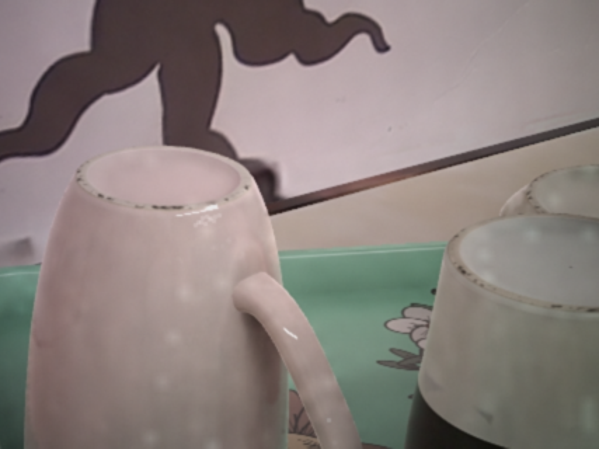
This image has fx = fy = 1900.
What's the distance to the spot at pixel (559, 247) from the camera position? 52.5 centimetres
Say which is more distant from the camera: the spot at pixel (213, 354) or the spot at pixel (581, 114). the spot at pixel (581, 114)
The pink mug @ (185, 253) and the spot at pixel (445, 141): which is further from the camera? the spot at pixel (445, 141)
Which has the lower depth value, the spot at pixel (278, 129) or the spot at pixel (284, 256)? the spot at pixel (284, 256)
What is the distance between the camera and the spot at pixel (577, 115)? 103.1 centimetres
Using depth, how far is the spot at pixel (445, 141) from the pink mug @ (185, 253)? 44.6 centimetres
